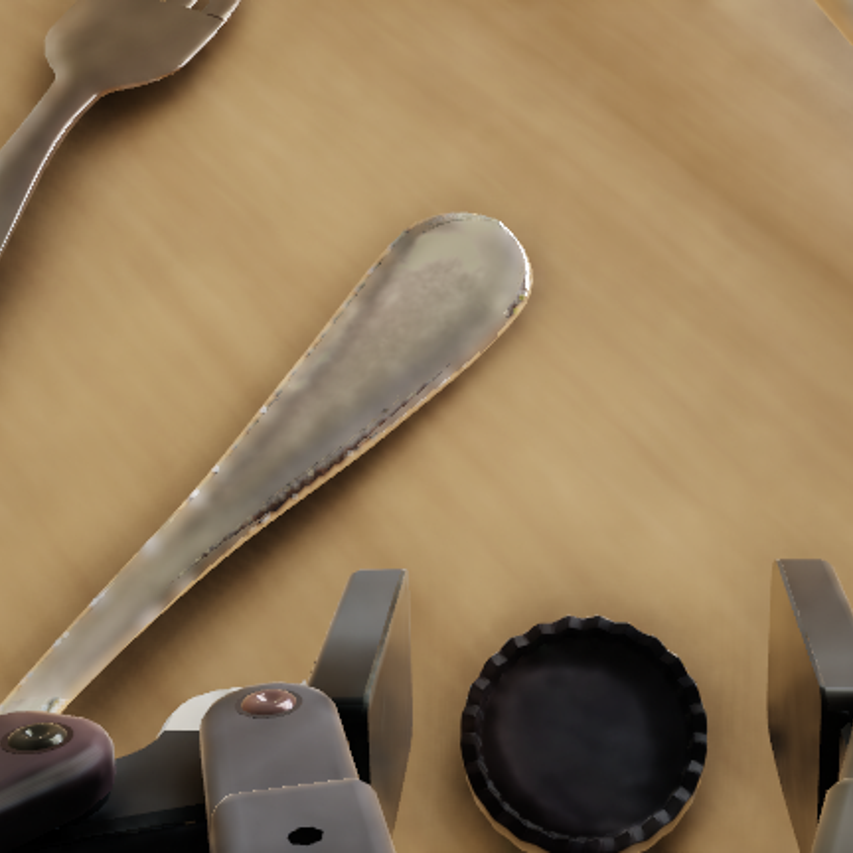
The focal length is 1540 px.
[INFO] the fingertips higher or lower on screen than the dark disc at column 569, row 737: higher
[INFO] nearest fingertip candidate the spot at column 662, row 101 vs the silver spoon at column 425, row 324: silver spoon at column 425, row 324
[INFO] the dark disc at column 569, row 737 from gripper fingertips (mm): 25
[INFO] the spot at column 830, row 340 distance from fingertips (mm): 77
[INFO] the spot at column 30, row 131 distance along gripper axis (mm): 80
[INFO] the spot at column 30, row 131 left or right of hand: left
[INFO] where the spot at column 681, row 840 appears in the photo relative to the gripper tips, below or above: below
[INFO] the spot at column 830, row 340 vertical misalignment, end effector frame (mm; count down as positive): -23
